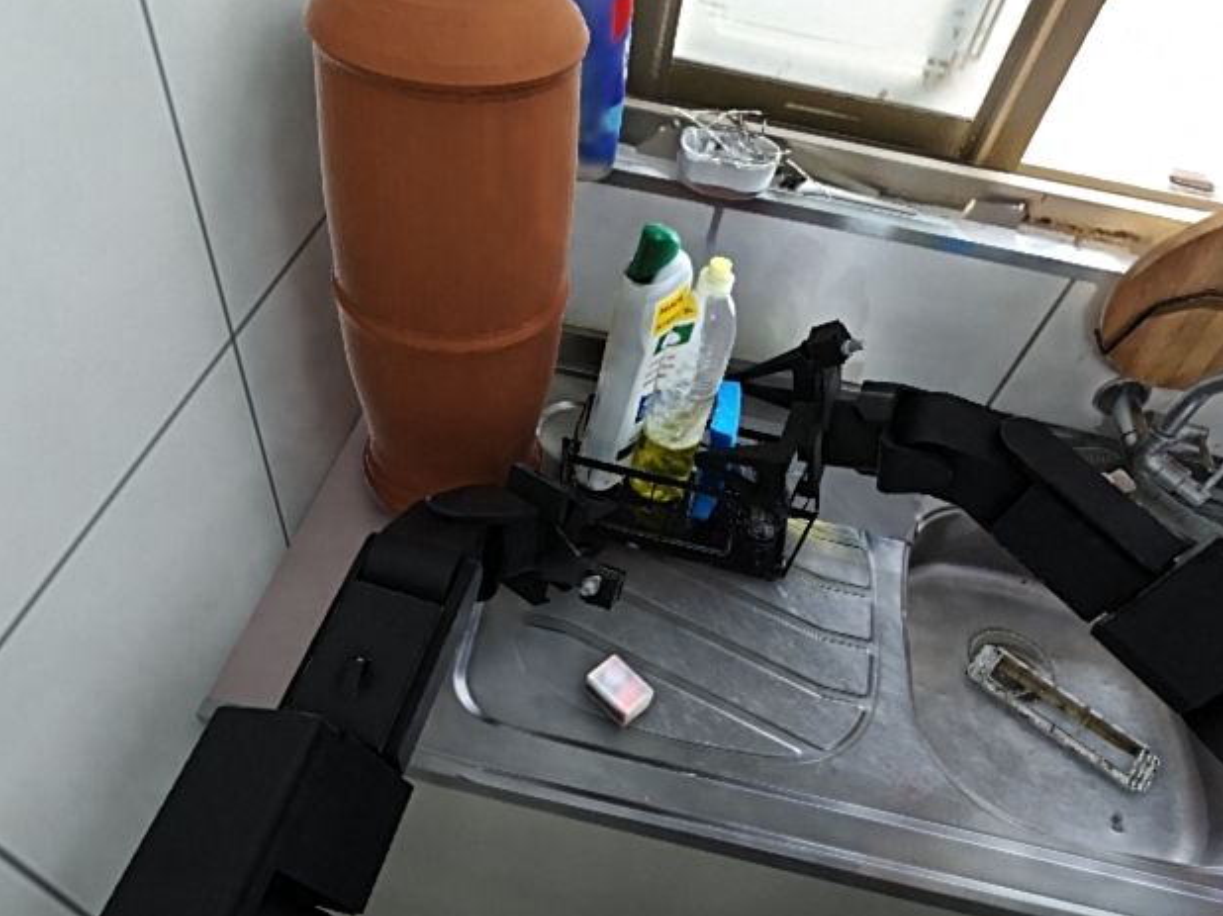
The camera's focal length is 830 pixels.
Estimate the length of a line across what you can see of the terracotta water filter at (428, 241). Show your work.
Actual span ≈ 17.1 cm
Edge pixels: (330, 234), (567, 253)
Apparent span = sqrt((567 - 330)^2 + (253 - 234)^2) = 238 px
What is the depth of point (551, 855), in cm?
81.3
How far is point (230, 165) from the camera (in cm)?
52.9
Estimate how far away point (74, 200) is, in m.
0.403
